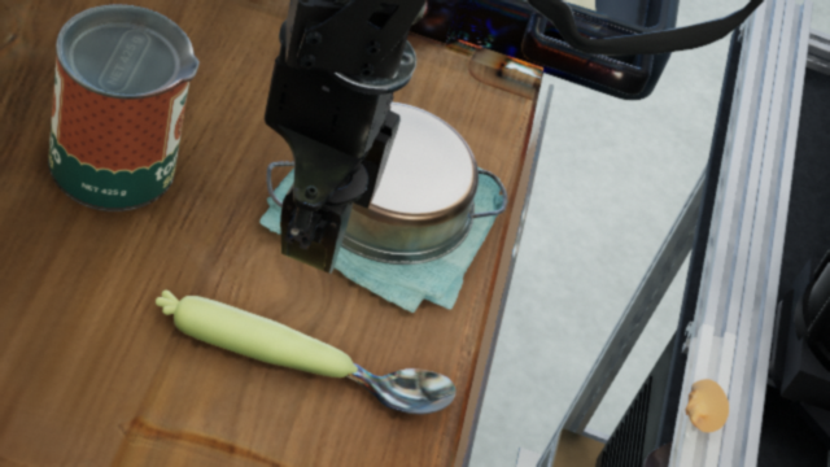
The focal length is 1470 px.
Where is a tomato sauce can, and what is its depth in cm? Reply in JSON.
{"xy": [123, 142], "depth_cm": 72.3}
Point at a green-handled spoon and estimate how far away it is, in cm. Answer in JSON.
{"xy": [250, 327], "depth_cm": 71.3}
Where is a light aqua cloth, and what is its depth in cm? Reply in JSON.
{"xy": [406, 286], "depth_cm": 76.7}
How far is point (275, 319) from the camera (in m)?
0.741
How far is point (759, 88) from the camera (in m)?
0.962
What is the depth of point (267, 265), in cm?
76.2
